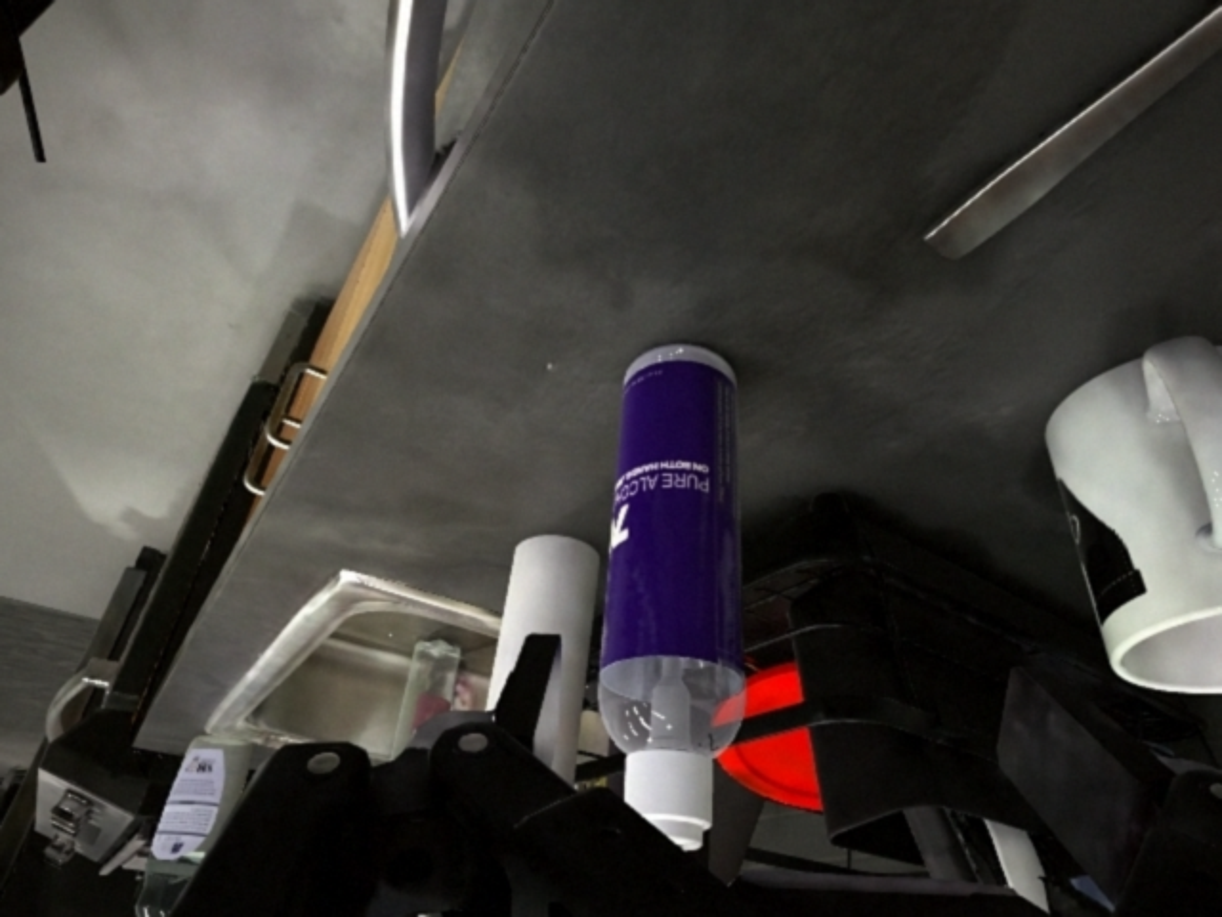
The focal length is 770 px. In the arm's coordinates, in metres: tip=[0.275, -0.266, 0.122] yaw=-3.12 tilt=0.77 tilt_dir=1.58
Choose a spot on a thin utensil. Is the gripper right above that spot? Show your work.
Thin utensil: pixel (1180, 56)
Going straight down, the gripper lands at: (746, 194)
Error right in the image ≈ 0.105 m
Error up in the image ≈ 0.053 m
Image right, in the arm's axes = (cos(yaw), sin(yaw)) = (cos(-3.12), sin(-3.12)) = (-1.000, -0.022)
Image up, in the arm's axes = (-sin(yaw), cos(yaw)) = (0.022, -1.000)
Move = error right × image right + error up × image up = 0.105 × (-1.000, -0.022) + 0.053 × (0.022, -1.000) = (-0.104, -0.055) m
Goal = tip + move = (0.275, -0.266) + (-0.104, -0.055) = (0.171, -0.321) m
Distance to move = √((-0.104)² + (-0.055)²) = 0.118 m
Lined up (within 0.02 m)? 0.118 ≥ 0.02, so no
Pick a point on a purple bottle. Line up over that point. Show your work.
Purple bottle: pixel (688, 705)
Going straight down, the gripper lands at: (746, 194)
Error right in the image ≈ -0.011 m
Error up in the image ≈ -0.071 m
Image right, in the arm's axes = (cos(yaw), sin(yaw)) = (cos(-3.12), sin(-3.12)) = (-1.000, -0.022)
Image up, in the arm's axes = (-sin(yaw), cos(yaw)) = (0.022, -1.000)
Move = error right × image right + error up × image up = -0.011 × (-1.000, -0.022) + (-0.071) × (0.022, -1.000) = (0.009, 0.071) m
Goal = tip + move = (0.275, -0.266) + (0.009, 0.071) = (0.284, -0.195) m
Distance to move = √(0.009² + 0.071²) = 0.072 m
Lined up before moving (within 0.02 m)? 0.072 ≥ 0.02, so no
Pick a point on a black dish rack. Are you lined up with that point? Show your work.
Black dish rack: pixel (776, 726)
Going straight down, the gripper lands at: (746, 194)
Error right in the image ≈ 0.034 m
Error up in the image ≈ -0.161 m
Image right, in the arm's axes = (cos(yaw), sin(yaw)) = (cos(-3.12), sin(-3.12)) = (-1.000, -0.022)
Image up, in the arm's axes = (-sin(yaw), cos(yaw)) = (0.022, -1.000)
Move = error right × image right + error up × image up = 0.034 × (-1.000, -0.022) + (-0.161) × (0.022, -1.000) = (-0.038, 0.160) m
Goal = tip + move = (0.275, -0.266) + (-0.038, 0.160) = (0.237, -0.106) m
Distance to move = √((-0.038)² + 0.160²) = 0.164 m
Lined up (within 0.02 m)? 0.164 ≥ 0.02, so no
